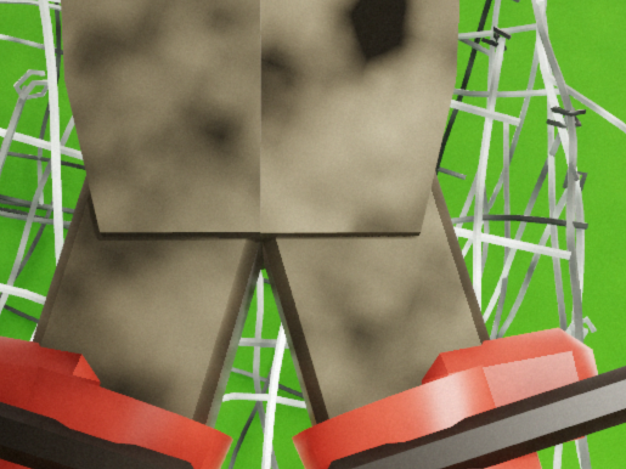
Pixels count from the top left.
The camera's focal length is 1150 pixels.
For this image, determine the depth of the spot at pixel (370, 16). Measure in centimeters. Reply in plain English. -> Close to 7.6cm.
The spot at pixel (503, 171) is how far from the camera, in centimeters? Reply in plain English. -> The spot at pixel (503, 171) sits about 33.6cm away.
The spot at pixel (258, 248) further away than the spot at pixel (55, 196)? -> Nope.
Camera-to-spot at pixel (343, 13) range, in centimeters? Reply in plain English. -> That's 7.6cm.
Could you estimate how far the spot at pixel (108, 326) is from the camera, in centimeters? Reply in plain English. -> Roughly 7.1cm.
